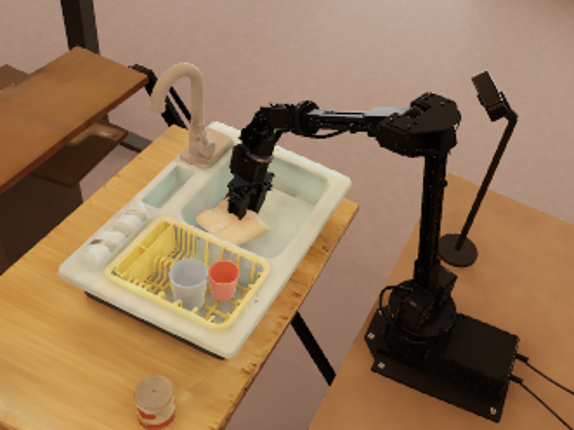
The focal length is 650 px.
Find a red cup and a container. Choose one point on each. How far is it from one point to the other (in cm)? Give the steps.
Red cup: at (219, 278), depth ≈ 92.6 cm
Container: at (160, 403), depth ≈ 77.7 cm
Difference across the image ≈ 14.3 cm
Depth difference = 92.6 − 77.7 = 14.9 cm
Total distance = √(difference across the image² + depth difference²) = √(14.3² + 14.9²) = 20.7 cm
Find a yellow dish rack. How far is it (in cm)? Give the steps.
Pixel: (129, 264)
Edges: (130, 243), (249, 300)
Span in pixels = √((249 − 130)² + (300 − 243)²) = 132 px
True span ≈ 18.8 cm
Distance = focal length × true span / span in pixels = 650 × 18.8 / 132 = 92.6 cm
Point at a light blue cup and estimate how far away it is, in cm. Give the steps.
Pixel: (184, 280)
Edges: (172, 285), (206, 285)
Span in pixels = 206 − 172 = 34 px
True span ≈ 4.3 cm
Distance = focal length × true span / span in pixels = 650 × 4.3 / 34 = 82.2 cm
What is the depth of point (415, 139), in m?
0.729
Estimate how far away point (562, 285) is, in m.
1.151
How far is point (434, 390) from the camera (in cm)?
94.5
